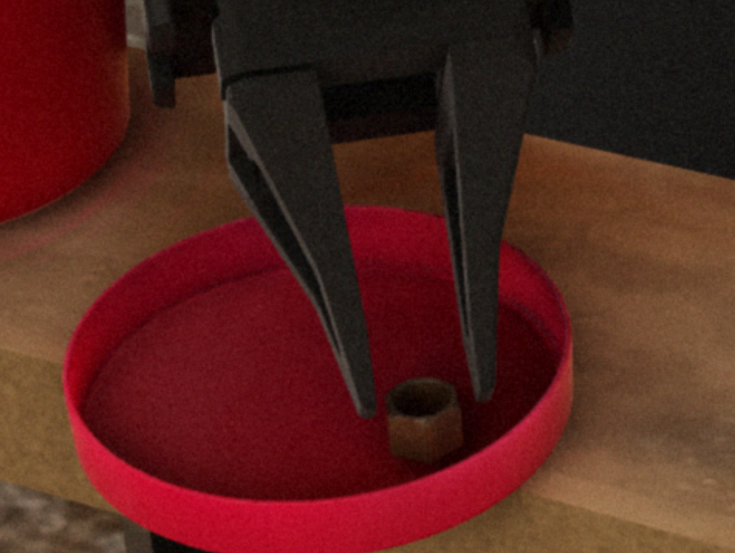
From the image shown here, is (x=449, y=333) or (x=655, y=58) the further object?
(x=655, y=58)

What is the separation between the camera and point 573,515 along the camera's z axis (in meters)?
0.817

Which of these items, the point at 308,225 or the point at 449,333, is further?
the point at 449,333

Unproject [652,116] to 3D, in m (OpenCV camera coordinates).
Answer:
(0.140, -0.078, 1.772)

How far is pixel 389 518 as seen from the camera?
2.628ft

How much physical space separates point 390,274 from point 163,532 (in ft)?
0.362

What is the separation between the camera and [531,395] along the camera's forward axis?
0.847 metres

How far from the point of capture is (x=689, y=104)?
177.9 cm

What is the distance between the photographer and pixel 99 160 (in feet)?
3.089

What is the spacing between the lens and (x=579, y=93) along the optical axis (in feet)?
5.890

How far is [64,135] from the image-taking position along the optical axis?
924 millimetres

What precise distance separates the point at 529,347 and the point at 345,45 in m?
0.097

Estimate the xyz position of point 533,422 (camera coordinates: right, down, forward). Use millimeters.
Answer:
(37, 33, 816)

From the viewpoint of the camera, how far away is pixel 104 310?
86.9cm

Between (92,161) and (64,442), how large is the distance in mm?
83

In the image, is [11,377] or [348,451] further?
[11,377]

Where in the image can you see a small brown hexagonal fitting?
(415, 414)

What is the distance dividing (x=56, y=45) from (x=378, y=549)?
0.177m
